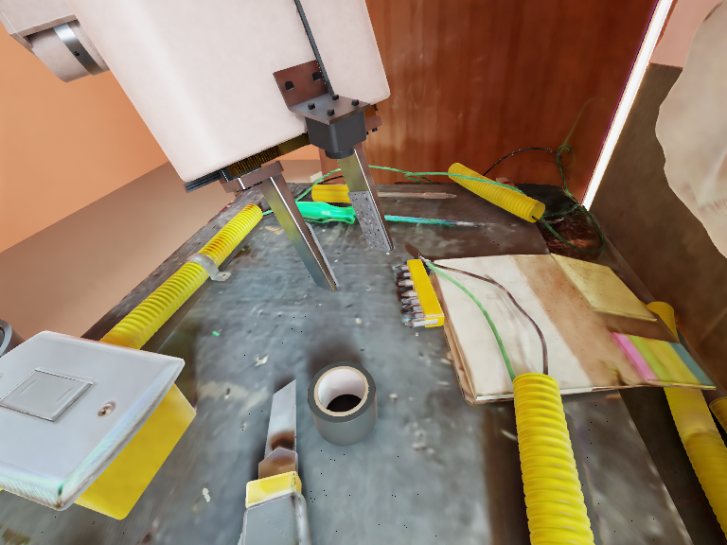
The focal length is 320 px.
What's the actual width across the black tape roll? A rough figure will do.
Looks like 4 centimetres.
How far from the camera would you say the short yellow conduit at x=492, y=190 is? A rough figure will do.
Around 40 centimetres.
Can you tell me which is farther away, the switch box or the yellow conduit at x=172, y=300?
It's the yellow conduit.
How far from the camera would you say the black tape roll is? A rough figure will do.
The black tape roll sits about 18 centimetres away.
